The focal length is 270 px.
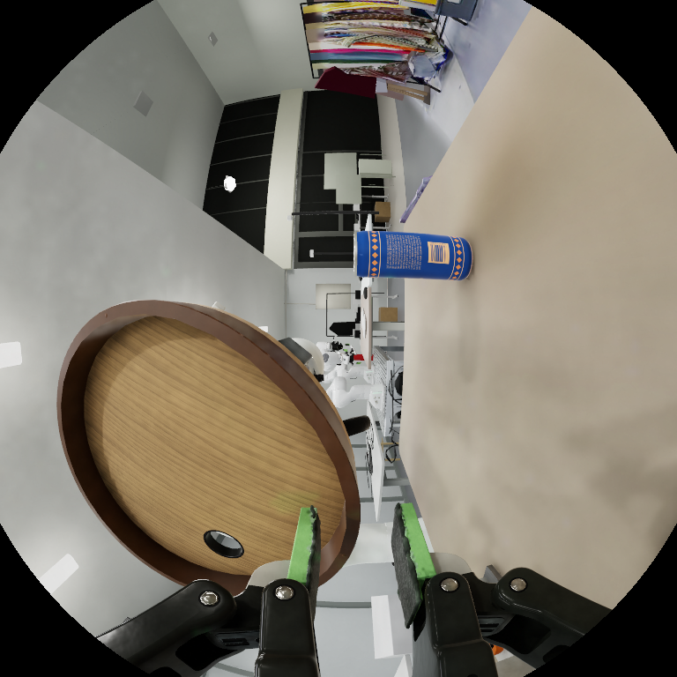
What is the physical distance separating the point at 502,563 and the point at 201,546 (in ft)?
0.79

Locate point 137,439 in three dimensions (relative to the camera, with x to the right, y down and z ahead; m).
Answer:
(-0.108, 0.054, 0.107)

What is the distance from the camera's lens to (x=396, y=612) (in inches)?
25.58

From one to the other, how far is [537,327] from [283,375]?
0.592 ft

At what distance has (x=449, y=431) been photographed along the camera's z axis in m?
0.33

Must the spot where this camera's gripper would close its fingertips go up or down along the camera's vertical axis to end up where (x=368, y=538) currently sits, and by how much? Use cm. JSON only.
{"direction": "down", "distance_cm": 39.5}

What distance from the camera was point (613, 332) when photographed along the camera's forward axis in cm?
8.5

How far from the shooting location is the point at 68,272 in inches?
39.16

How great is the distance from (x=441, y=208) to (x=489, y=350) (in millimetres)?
236

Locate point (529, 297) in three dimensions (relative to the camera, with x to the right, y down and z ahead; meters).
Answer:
(0.146, -0.031, 0.166)

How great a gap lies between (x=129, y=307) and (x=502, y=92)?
1.023 ft

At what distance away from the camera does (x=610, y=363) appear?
0.09 meters

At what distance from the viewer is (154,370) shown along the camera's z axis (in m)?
0.10

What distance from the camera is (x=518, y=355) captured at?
0.18 meters

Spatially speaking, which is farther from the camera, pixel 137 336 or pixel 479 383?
pixel 479 383

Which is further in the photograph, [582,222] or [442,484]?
[442,484]

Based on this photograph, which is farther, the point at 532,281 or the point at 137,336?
the point at 532,281

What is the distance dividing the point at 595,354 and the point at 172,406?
22.3 cm

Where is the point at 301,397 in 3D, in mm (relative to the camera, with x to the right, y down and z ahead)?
(-12, 19, 85)

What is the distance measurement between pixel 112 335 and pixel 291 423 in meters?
0.10

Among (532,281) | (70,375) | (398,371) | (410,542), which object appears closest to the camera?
(410,542)

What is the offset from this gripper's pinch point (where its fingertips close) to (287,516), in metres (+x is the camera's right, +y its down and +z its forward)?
(-0.034, 0.014, 0.022)

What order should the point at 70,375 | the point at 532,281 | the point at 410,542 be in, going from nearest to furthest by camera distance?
the point at 410,542 → the point at 70,375 → the point at 532,281

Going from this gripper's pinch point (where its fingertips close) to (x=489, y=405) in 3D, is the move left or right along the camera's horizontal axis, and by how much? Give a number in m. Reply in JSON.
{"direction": "right", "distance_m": 0.140}

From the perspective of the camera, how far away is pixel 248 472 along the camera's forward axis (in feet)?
0.35

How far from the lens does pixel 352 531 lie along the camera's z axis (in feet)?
0.29

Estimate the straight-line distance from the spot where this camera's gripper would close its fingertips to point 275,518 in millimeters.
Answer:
49
